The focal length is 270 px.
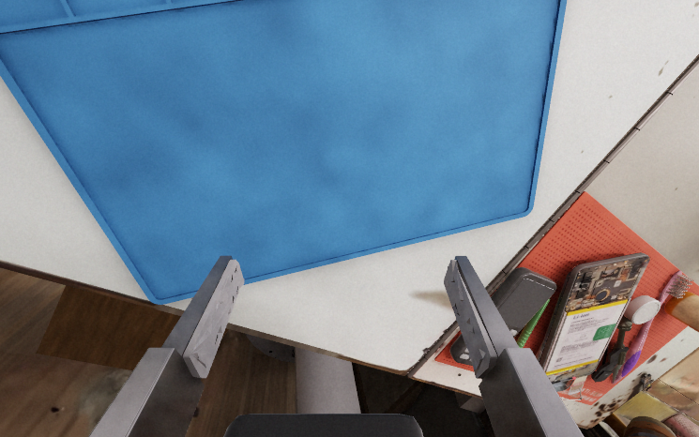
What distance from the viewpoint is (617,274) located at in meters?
0.232

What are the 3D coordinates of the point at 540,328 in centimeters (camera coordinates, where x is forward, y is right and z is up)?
(27.4, 19.7, -11.3)

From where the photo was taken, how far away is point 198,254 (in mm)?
172

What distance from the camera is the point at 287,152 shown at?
0.508ft

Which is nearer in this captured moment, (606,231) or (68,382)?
(606,231)

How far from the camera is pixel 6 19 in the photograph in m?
0.112

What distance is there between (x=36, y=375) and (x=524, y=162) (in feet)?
4.305

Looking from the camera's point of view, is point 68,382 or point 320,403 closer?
point 320,403

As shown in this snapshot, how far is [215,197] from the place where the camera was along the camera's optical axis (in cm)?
15.9

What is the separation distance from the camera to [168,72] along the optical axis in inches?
5.10

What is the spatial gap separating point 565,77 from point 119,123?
0.258 m

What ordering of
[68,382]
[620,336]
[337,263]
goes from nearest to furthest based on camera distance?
[337,263]
[620,336]
[68,382]

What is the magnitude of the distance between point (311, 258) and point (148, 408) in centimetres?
12.7

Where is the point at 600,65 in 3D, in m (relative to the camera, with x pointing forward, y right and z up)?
(0.170, 0.161, 0.098)

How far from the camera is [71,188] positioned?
0.147 m

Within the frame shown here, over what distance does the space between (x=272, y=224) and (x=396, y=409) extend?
115.4 cm

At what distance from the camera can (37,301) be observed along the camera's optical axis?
958mm
